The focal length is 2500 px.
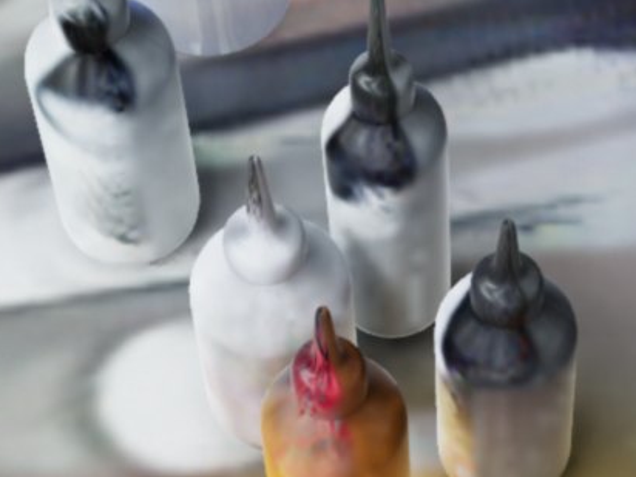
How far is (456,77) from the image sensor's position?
92.1 centimetres

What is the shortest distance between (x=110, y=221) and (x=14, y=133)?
0.08 metres

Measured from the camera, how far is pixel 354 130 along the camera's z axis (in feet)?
2.54

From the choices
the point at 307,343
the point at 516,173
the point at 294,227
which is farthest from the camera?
the point at 516,173

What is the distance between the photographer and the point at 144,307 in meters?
0.87

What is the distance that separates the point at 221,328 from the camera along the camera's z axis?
0.78 metres

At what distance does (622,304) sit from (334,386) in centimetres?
18.7

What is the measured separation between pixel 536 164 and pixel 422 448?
4.78 inches

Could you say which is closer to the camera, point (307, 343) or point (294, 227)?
point (307, 343)

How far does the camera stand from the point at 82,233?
34.25 inches

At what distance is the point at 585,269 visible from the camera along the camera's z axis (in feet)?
2.87

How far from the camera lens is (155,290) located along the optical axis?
2.880 feet

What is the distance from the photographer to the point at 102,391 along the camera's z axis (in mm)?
857

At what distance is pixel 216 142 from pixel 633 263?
0.16m

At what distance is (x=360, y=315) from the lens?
0.85m

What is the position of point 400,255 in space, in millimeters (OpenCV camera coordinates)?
(27, 6, 814)

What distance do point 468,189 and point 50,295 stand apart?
15.3 centimetres

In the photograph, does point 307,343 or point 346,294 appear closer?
point 307,343

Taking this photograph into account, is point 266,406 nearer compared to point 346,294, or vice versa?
point 266,406

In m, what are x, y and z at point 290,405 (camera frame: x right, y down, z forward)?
(-0.008, 0.048, 0.727)

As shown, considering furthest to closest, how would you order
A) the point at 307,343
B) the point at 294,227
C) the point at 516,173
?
1. the point at 516,173
2. the point at 294,227
3. the point at 307,343

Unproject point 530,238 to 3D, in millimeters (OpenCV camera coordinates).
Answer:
(75, 0, 881)

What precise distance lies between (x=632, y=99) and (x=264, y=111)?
0.13 m
